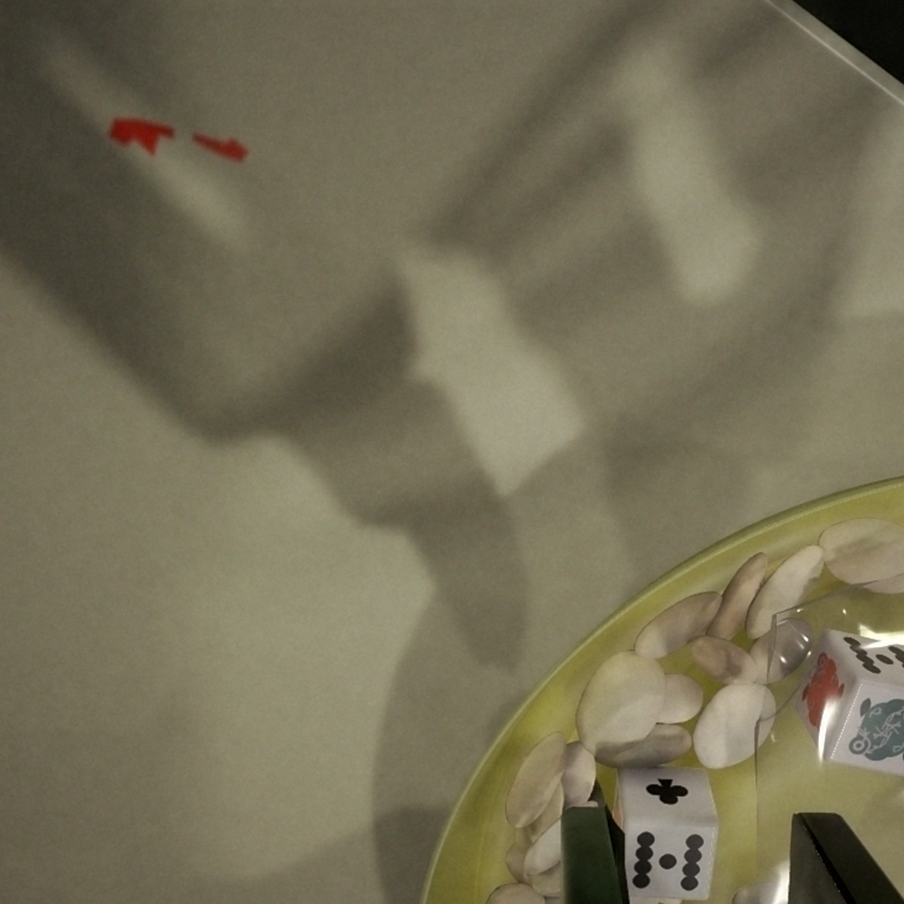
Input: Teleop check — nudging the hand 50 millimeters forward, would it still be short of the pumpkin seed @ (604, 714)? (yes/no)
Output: No
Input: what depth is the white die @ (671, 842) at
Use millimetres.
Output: 177 millimeters
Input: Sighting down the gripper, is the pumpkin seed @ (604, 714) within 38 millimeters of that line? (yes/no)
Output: Yes
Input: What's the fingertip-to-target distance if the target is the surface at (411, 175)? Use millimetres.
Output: 110 millimeters
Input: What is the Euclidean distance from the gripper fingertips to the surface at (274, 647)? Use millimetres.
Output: 78 millimeters
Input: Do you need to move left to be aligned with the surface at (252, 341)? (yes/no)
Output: Yes
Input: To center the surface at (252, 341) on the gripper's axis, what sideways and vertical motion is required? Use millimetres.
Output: Left: 67 millimeters, then up: 78 millimeters
